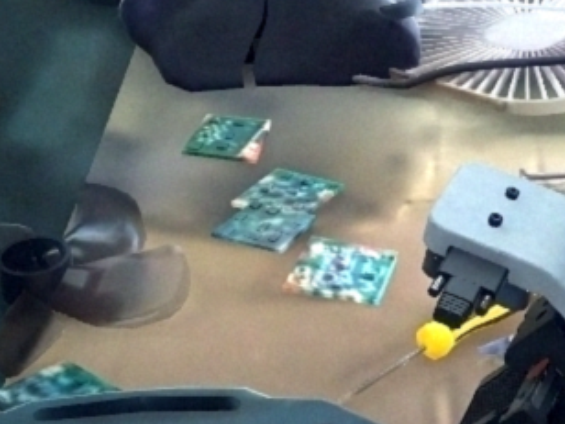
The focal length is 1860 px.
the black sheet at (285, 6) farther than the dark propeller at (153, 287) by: 21.8 centimeters.
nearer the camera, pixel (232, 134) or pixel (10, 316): Pixel (10, 316).
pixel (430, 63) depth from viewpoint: 106.0 centimeters.
